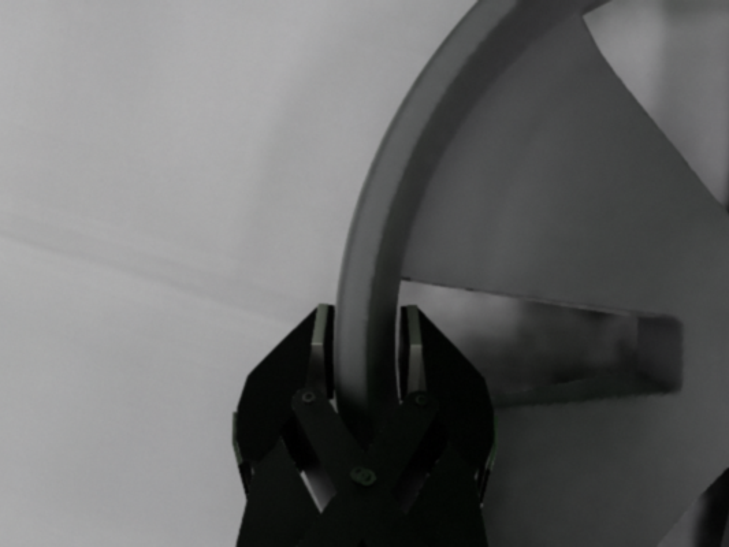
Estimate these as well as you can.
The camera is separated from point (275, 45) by 8.3in.
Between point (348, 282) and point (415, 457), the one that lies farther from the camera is point (348, 282).
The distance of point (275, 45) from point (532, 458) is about 7.7in.
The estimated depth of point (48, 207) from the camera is 8.9in.
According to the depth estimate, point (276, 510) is 3.8in from the camera.
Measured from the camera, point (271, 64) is 8.3in away.
